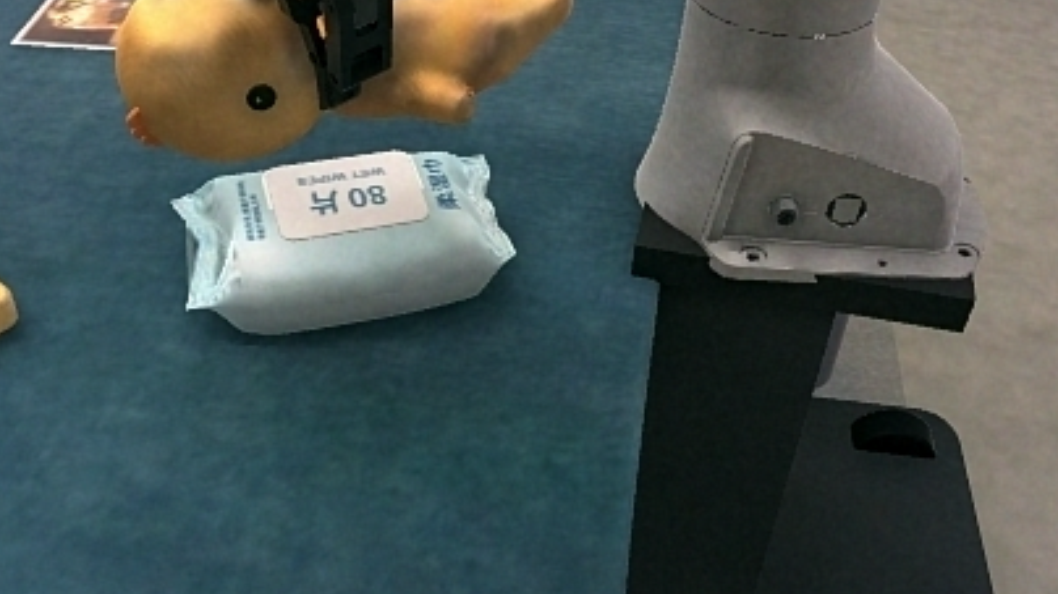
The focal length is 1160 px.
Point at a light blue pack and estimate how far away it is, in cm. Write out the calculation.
Location: (291, 273)
Endpoints: (189, 263), (494, 218)
Apparent size = √((494 - 189)² + (263 - 218)²) = 308 px
Physical size ≈ 18.9 cm
Distance = focal length · physical size / apparent size = 1160 · 18.9 / 308 = 71.2 cm
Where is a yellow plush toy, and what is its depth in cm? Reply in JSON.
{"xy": [195, 58], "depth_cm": 49.1}
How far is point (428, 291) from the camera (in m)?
0.68
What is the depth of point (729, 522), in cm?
87.5
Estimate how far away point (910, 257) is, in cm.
70.5
